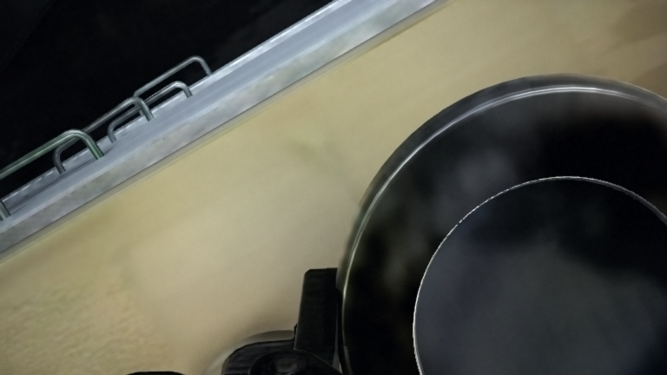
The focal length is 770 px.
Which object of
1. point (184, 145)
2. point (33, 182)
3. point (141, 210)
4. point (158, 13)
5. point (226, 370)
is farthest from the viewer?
point (158, 13)

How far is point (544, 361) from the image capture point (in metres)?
0.149

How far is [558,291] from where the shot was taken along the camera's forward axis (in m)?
0.143

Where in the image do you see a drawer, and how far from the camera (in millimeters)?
[143, 108], 673 millimeters

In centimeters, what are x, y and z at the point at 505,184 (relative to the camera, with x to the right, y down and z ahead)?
(3.0, -0.1, 13.4)

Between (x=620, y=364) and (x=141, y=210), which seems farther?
(x=141, y=210)

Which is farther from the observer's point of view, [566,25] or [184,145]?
[184,145]

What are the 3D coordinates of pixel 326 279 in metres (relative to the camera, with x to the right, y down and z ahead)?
(-0.001, 0.018, 0.148)

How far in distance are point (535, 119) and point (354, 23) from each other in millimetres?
179

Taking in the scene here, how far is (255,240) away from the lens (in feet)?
0.895

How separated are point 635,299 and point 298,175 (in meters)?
0.143

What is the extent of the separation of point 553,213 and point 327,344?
47 mm

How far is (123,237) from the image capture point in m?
0.275

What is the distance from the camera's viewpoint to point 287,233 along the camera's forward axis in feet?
0.892

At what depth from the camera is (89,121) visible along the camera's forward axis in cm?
114.9

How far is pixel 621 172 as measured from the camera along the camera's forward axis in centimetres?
13.3

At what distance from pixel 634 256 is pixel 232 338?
176mm

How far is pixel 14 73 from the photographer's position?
113.5 centimetres
